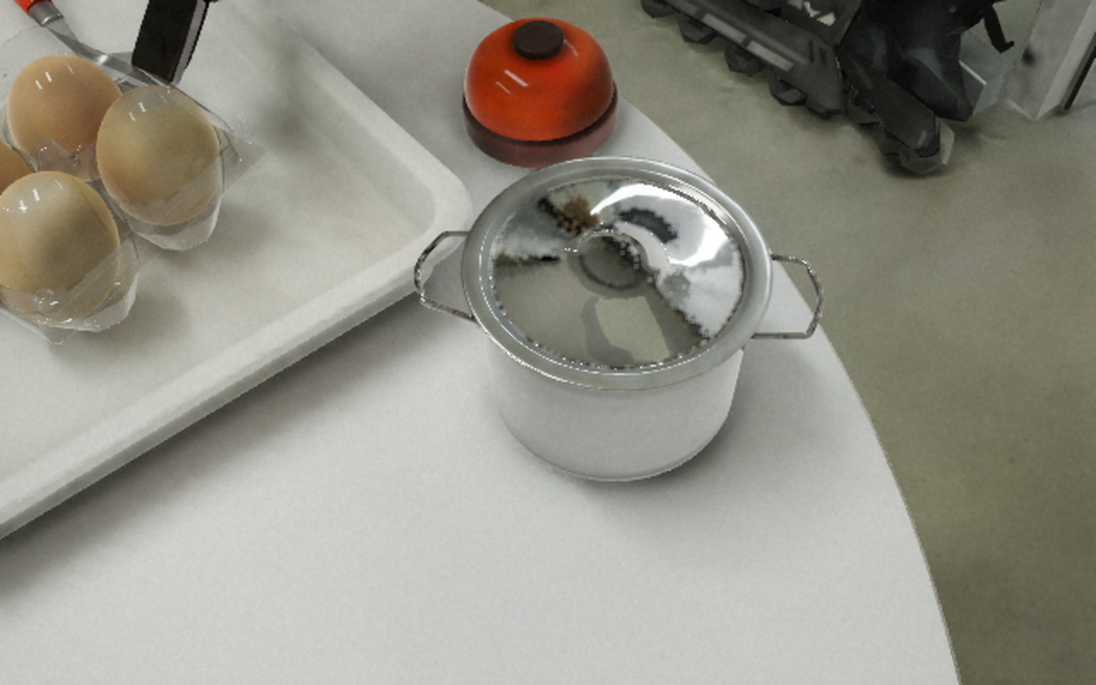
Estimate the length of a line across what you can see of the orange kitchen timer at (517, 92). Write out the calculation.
True size ≈ 6.9 cm
Endpoints: (462, 92), (618, 92)
Size in pixels = 618 - 462 = 156 px
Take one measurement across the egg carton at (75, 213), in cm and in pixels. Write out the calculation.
True size ≈ 10.2 cm
Endpoints: (20, 325), (146, 71)
Size in pixels = √((146 - 20)² + (325 - 71)²) = 284 px
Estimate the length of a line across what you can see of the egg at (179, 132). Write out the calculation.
True size ≈ 1.5 cm
Endpoints: (167, 114), (191, 150)
Size in pixels = √((191 - 167)² + (150 - 114)²) = 43 px
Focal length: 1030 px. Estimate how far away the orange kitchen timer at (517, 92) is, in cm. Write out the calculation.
Depth = focal length × true size / size in pixels = 1030 × 6.9 / 156 = 45.6 cm
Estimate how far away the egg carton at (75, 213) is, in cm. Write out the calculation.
Depth = focal length × true size / size in pixels = 1030 × 10.2 / 284 = 37.0 cm
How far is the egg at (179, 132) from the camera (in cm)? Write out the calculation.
Depth = focal length × true size / size in pixels = 1030 × 1.5 / 43 = 35.9 cm
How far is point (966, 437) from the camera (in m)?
1.194
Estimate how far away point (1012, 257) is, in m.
1.349
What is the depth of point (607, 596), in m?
0.337
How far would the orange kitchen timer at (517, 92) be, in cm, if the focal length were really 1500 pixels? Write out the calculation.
Depth = focal length × true size / size in pixels = 1500 × 6.9 / 156 = 66.3 cm
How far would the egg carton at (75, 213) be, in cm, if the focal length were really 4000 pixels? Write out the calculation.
Depth = focal length × true size / size in pixels = 4000 × 10.2 / 284 = 143.7 cm
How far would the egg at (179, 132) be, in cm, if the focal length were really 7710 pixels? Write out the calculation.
Depth = focal length × true size / size in pixels = 7710 × 1.5 / 43 = 269.0 cm
